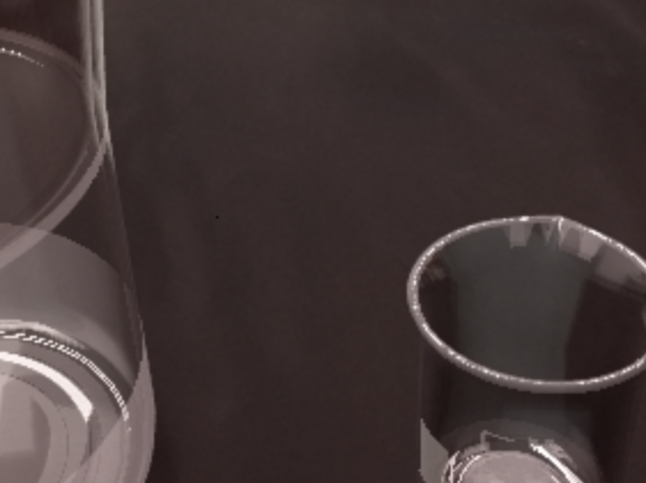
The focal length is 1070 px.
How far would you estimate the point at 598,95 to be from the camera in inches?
12.11

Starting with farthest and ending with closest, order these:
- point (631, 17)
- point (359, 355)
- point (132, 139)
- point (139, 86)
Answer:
point (631, 17), point (139, 86), point (132, 139), point (359, 355)

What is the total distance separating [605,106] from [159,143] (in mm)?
125

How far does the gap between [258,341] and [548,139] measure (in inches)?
4.22

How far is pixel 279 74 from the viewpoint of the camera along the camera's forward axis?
0.322 m

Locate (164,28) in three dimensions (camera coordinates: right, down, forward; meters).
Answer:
(-0.053, -0.071, 0.349)

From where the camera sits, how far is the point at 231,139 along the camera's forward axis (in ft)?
0.967

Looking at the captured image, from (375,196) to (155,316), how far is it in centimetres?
6.7

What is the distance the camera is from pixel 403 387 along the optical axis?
220 mm

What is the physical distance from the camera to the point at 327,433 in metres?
0.211

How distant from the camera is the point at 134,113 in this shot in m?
0.307

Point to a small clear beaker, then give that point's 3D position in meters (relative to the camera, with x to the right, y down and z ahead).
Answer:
[488, 435], at (0.025, 0.029, 0.163)

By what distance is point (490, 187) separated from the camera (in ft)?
0.899

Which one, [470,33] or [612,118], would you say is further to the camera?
[470,33]

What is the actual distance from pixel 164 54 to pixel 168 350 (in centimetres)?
13.6

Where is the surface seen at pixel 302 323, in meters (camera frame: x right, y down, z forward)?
(-0.005, 0.018, 0.236)

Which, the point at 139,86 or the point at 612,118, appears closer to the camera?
the point at 612,118

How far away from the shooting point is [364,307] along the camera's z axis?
0.239 m
